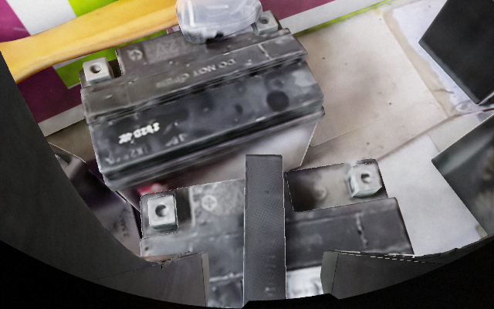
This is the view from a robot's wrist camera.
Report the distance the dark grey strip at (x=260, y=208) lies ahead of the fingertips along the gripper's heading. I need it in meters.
0.034 meters
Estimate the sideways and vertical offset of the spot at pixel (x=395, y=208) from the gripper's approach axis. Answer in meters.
right: 0.058 meters / down: 0.014 meters
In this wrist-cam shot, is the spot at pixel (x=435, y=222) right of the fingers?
yes
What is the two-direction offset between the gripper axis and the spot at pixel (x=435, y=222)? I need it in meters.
right: 0.119 meters / down: 0.074 meters
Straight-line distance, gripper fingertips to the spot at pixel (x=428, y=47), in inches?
9.7 inches
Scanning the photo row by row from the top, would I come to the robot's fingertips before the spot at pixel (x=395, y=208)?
no
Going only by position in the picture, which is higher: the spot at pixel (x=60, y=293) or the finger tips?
the finger tips
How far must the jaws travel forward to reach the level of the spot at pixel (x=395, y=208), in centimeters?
3.8 centimeters
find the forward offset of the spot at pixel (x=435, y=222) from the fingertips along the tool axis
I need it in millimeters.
105 millimeters
